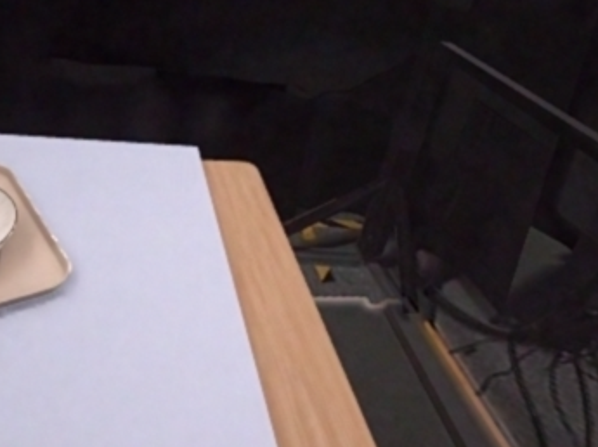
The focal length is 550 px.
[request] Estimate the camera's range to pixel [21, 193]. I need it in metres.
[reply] 0.640
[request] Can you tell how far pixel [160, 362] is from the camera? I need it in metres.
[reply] 0.495
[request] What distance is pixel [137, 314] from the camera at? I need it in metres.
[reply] 0.537
